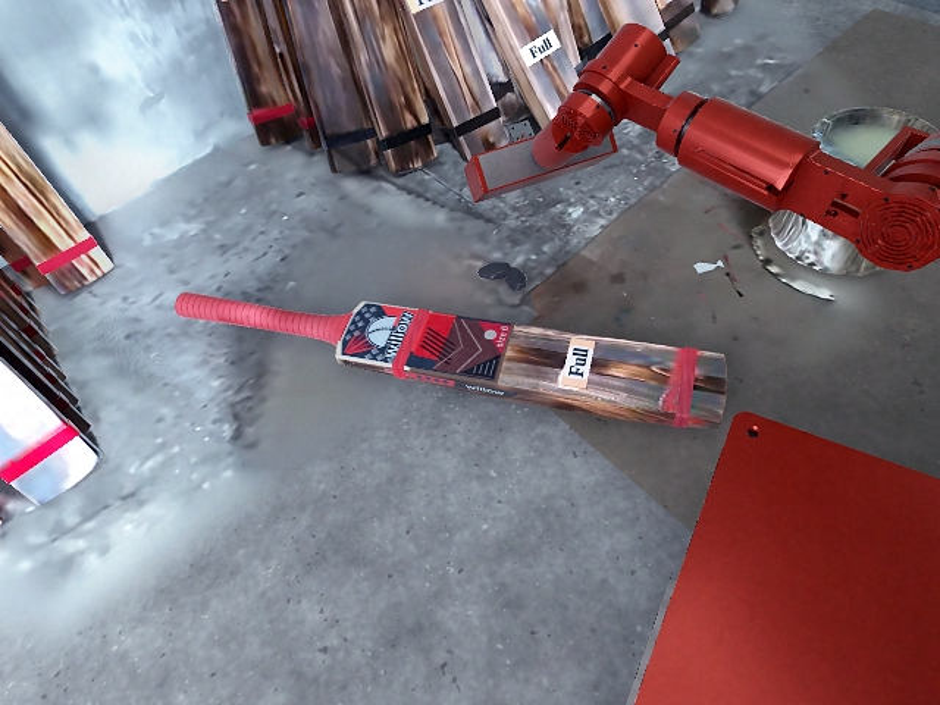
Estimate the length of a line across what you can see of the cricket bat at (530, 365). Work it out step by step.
Actual size ≈ 85.1 cm
Edge pixels: (177, 314), (726, 394)
Size in the image = √((726 − 177)² + (394 − 314)²) = 555 px
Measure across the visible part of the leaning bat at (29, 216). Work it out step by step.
Actual size ≈ 10.6 cm
Edge pixels: (7, 234), (58, 194)
Size in the image = √((58 − 7)² + (234 − 194)²) = 65 px
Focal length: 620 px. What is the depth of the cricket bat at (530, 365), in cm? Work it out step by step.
Depth = focal length × actual size ÷ size in the image = 620 × 85.1 ÷ 555 = 95.1 cm
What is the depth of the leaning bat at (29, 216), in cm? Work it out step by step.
Depth = focal length × actual size ÷ size in the image = 620 × 10.6 ÷ 65 = 101.1 cm
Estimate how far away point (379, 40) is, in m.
1.132
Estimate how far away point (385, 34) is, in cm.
113.5
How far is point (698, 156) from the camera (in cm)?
50.0
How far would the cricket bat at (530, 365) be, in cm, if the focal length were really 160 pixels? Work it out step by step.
Depth = focal length × actual size ÷ size in the image = 160 × 85.1 ÷ 555 = 24.5 cm
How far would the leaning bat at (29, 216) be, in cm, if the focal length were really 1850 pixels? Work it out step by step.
Depth = focal length × actual size ÷ size in the image = 1850 × 10.6 ÷ 65 = 301.7 cm
